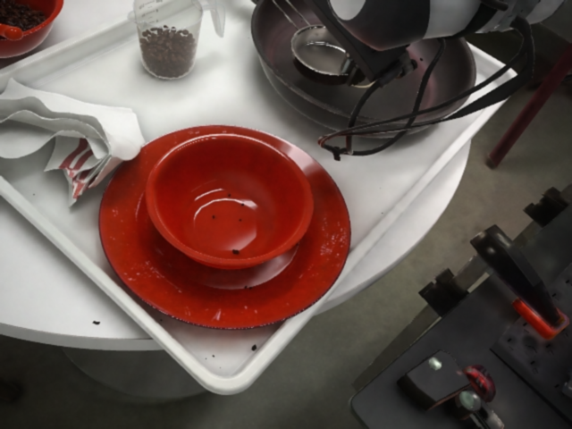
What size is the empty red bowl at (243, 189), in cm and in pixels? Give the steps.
Actual size ≈ 16.2 cm
Edge pixels: (145, 201), (313, 201)
Size in the image = 313 − 145 = 168 px
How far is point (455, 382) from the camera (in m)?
0.415
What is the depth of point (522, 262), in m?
0.471
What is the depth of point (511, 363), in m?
0.456
